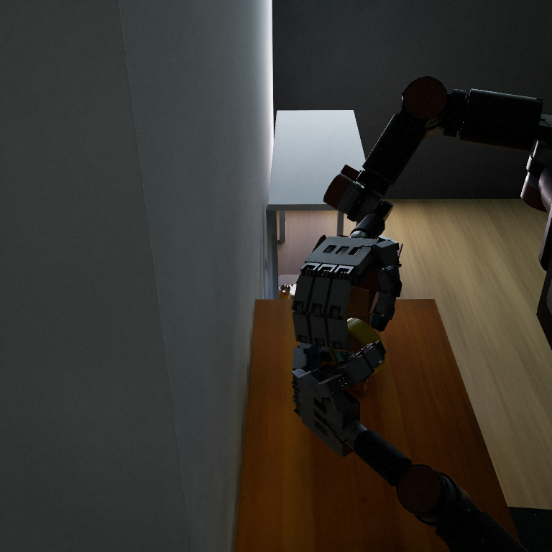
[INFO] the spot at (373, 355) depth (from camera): 1.02 m
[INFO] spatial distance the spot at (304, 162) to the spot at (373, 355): 1.65 m
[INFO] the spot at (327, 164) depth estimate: 2.53 m
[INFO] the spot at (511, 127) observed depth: 1.21 m
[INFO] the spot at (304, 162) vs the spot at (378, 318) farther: The spot at (304, 162)
